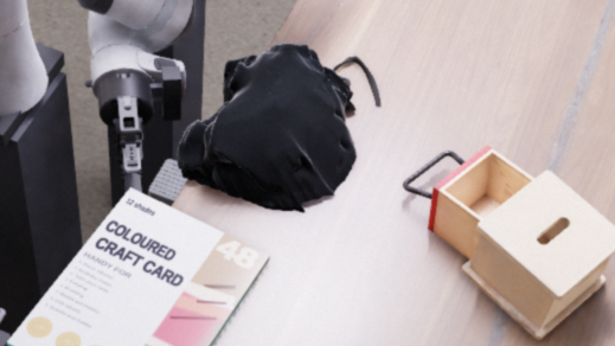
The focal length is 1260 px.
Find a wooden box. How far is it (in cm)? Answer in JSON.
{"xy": [535, 261], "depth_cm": 165.6}
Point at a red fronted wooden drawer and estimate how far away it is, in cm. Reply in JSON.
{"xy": [491, 187], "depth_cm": 182.3}
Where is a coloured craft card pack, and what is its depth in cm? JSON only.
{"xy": [155, 340], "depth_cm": 159.8}
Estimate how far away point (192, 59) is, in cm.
241.7
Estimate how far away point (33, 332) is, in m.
1.57
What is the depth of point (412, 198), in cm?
181.6
